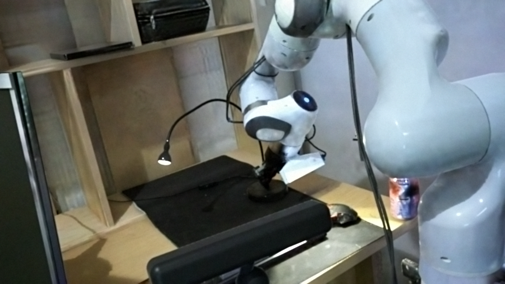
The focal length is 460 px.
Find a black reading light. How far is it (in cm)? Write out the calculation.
Location: (260, 193)
Endpoints: (247, 195), (287, 187)
Size in pixels = √((287 - 247)² + (195 - 187)²) = 41 px
Real size ≈ 11.9 cm
Distance = focal length · real size / size in pixels = 460 · 11.9 / 41 = 133.5 cm
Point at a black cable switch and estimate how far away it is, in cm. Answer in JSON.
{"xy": [201, 186], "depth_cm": 142.7}
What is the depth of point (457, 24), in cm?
130.5
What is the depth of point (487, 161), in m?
0.577
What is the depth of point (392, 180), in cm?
109.2
